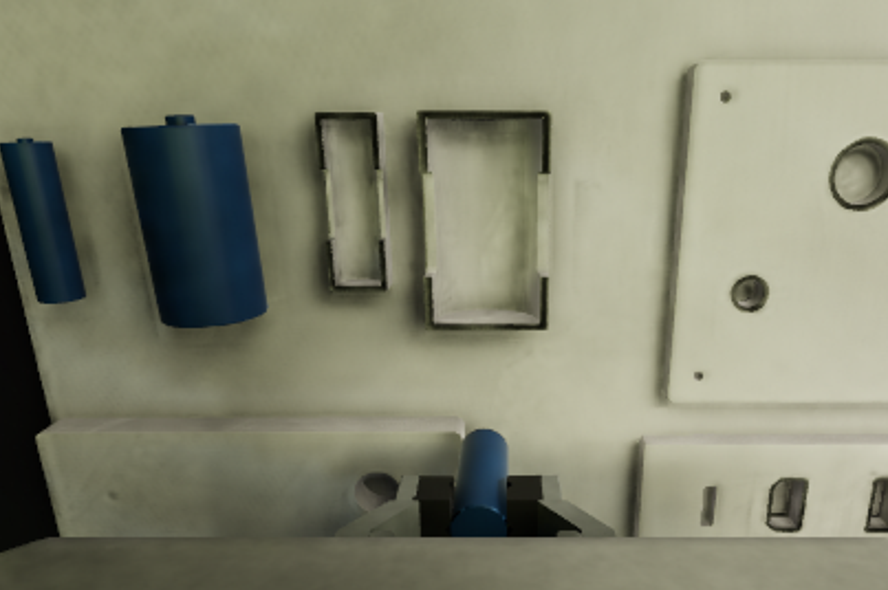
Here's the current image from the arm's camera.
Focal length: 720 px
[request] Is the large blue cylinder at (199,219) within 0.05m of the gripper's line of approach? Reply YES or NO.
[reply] NO
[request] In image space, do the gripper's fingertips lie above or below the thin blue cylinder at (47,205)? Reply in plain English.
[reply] In the image, the gripper's fingertips are below the thin blue cylinder at (47,205).
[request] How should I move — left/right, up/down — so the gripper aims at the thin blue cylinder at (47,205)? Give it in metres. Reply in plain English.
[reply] Shift it 0.137m left and 0.076m up.
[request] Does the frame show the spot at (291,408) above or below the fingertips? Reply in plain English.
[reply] The spot at (291,408) appears above the fingertips in the frame.
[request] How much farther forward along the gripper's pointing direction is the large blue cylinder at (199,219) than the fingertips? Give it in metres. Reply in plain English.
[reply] 0.029m more.
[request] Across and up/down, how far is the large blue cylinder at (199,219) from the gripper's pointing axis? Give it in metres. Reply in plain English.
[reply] You'd move 0.082m left and 0.075m up.
